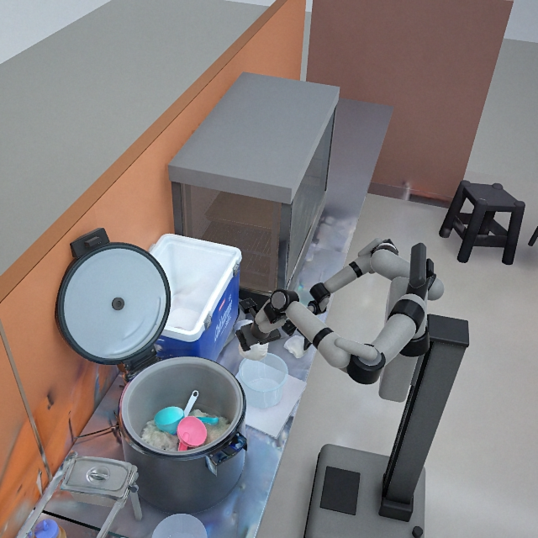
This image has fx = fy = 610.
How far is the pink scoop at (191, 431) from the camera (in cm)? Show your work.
Real size ≈ 9.5 cm
Edges: (191, 416), (192, 447)
Size in the image = √((192 - 191)² + (447 - 416)²) = 31 px
Distance from the camera = focal length × real size / size in the image = 610 × 9.5 / 31 = 186.9 cm
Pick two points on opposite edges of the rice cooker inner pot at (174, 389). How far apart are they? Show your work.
Real size ≈ 35.6 cm
Edges: (122, 405), (242, 405)
Size in the image = 242 - 122 = 120 px
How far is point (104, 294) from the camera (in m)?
1.830
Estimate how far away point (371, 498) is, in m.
2.577
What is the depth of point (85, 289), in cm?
178.9
